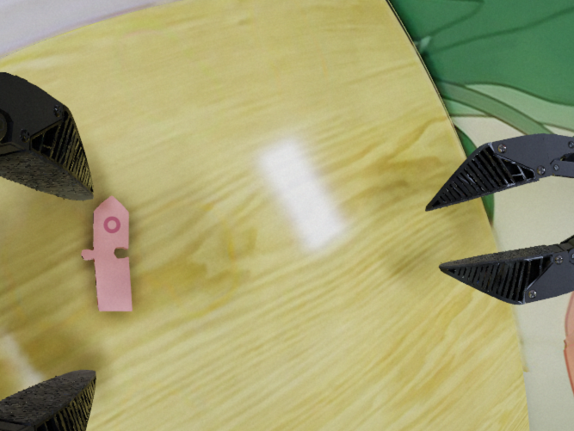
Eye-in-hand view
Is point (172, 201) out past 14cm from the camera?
Yes.
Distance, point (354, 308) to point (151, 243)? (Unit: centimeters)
15.8cm.
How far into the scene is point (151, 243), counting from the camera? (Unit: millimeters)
238mm.
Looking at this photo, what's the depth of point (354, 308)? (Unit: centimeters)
30.4cm.
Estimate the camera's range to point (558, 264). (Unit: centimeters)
19.4cm.
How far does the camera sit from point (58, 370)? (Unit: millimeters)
198mm.
